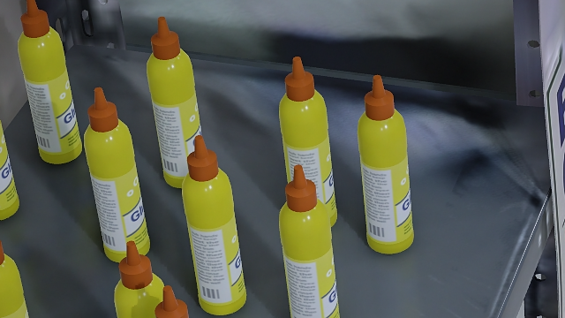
Q1. Work out how far the spot at (11, 192) is from the yellow glue bottle at (301, 231).
A1. 9.5 in

Q2. Which would the camera see as farther away: the spot at (11, 192) or the yellow glue bottle at (301, 231)?
A2. the spot at (11, 192)

Q3. Measure the straight-line distance from the spot at (213, 225) to the spot at (365, 132).
A3. 4.0 in

Q4. Depth of the spot at (213, 225) from the viewer?
A4. 44.1 in

Q5. what is distance between the spot at (320, 195) and the spot at (173, 102)
A5. 4.2 in

Q6. What's the camera's distance to the spot at (139, 212)?
A6. 46.8 in

